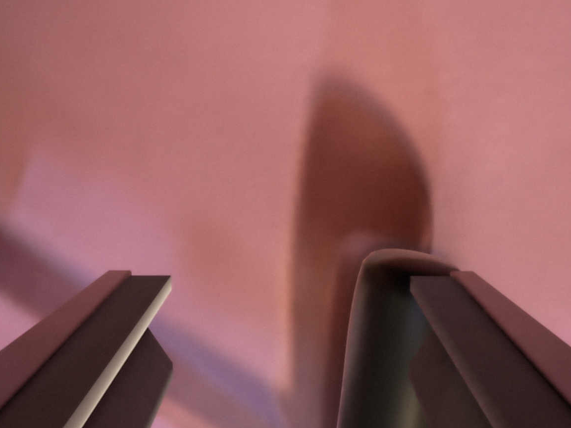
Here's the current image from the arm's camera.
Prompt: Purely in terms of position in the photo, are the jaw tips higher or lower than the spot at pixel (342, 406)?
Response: Higher

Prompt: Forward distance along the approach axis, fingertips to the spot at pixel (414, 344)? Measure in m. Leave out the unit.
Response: 0.037

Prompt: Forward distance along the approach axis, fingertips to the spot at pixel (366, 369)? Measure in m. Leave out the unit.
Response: 0.042

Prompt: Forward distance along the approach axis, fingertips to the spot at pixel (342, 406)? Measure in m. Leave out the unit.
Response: 0.050

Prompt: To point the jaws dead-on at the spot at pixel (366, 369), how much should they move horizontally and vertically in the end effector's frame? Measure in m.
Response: right 0.019, then down 0.028

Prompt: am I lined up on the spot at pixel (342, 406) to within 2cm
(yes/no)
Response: No

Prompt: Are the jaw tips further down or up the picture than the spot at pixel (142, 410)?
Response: Up

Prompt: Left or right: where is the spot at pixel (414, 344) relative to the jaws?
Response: right

